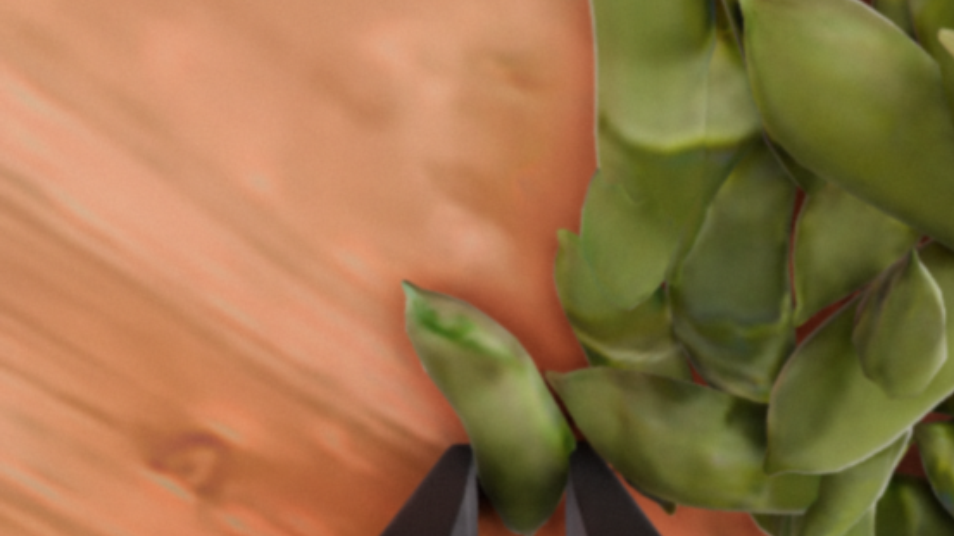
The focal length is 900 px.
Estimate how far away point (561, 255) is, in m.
0.104
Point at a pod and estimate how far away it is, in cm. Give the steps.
Position in the image: (514, 443)
Edges: (446, 295), (553, 513)
Apparent size = sqrt((553 - 446)^2 + (513 - 295)^2) = 243 px
True size: about 3.0 cm
Depth = focal length * true size / apparent size = 900 * 3.0 / 243 = 11.1 cm
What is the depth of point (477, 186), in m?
0.106
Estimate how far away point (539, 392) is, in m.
0.106
